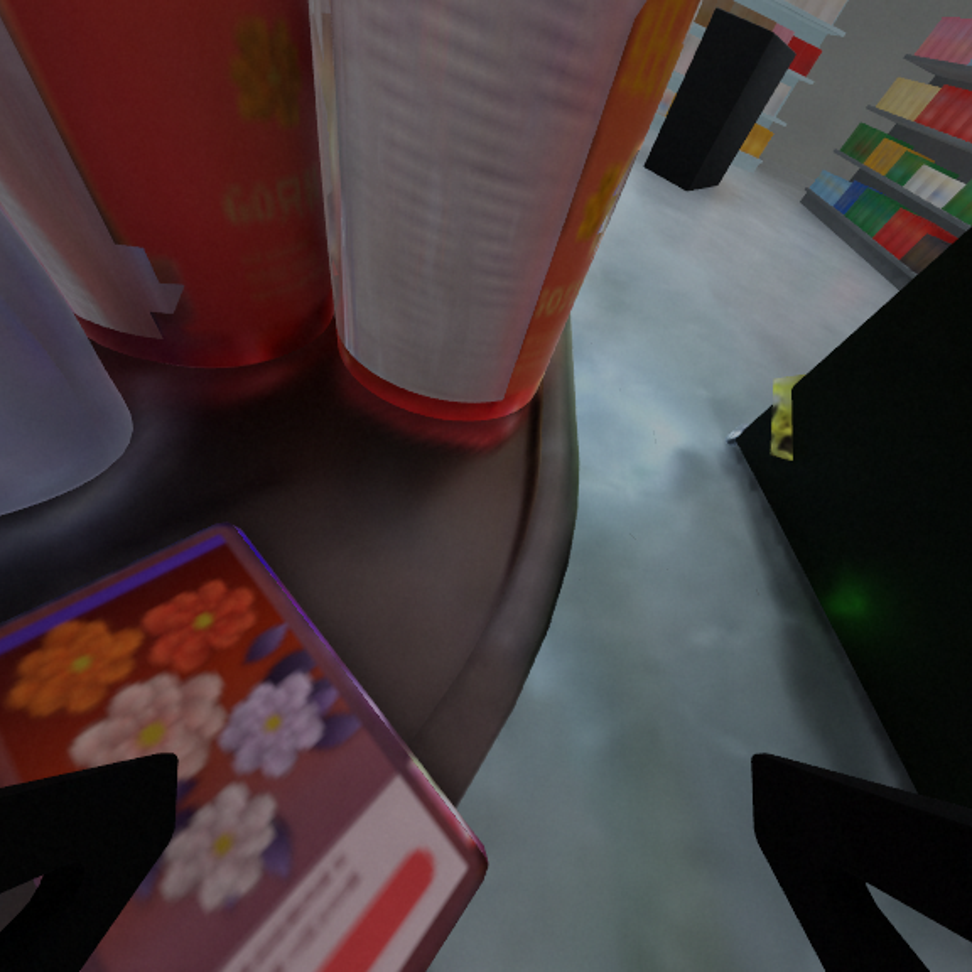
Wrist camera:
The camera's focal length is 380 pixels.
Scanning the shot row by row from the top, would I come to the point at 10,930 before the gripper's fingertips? no
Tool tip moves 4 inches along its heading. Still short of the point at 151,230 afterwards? no
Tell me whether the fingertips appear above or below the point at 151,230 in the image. below
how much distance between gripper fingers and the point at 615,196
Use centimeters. 18.7
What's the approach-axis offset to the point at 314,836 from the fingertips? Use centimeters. 3.5
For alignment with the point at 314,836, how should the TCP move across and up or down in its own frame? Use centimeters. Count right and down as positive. [-4.2, 3.6]
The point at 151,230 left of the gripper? yes
